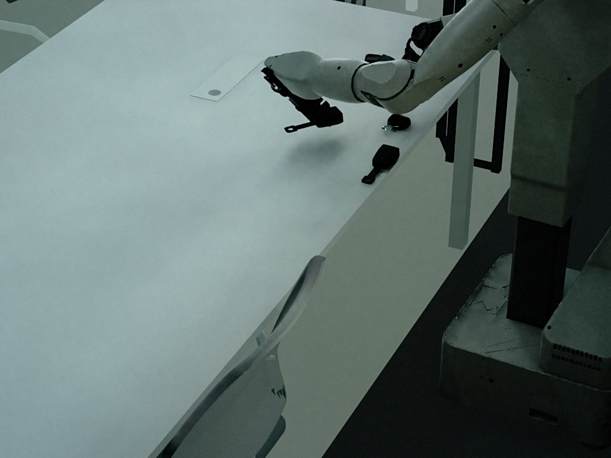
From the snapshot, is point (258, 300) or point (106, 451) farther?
point (258, 300)

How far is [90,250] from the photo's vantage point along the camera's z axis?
3453 millimetres

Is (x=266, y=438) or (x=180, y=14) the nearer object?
(x=266, y=438)

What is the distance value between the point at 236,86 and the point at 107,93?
0.363 meters

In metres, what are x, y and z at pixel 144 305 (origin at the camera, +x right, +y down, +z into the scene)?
(-0.360, 0.170, 3.270)

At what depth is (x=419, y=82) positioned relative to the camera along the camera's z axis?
130.92 inches

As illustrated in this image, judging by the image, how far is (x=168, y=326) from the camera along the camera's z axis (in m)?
3.203

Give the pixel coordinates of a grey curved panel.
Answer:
[247, 389]

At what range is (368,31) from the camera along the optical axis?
4.464 m

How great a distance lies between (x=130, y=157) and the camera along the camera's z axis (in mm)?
3822

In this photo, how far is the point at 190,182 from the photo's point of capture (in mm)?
3716

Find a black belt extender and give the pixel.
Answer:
(398, 124)

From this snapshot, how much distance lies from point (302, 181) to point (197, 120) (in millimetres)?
431

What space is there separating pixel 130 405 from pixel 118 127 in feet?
3.855

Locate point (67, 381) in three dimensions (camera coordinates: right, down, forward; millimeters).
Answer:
(-495, 316, 3043)

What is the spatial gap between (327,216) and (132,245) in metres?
0.483

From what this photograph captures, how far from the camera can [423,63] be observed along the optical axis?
3327mm

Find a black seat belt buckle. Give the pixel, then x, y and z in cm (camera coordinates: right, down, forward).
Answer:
(380, 160), at (19.2, -17.7, 376.1)

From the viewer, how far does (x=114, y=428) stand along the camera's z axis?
291.9 cm

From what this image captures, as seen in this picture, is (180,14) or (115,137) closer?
(115,137)
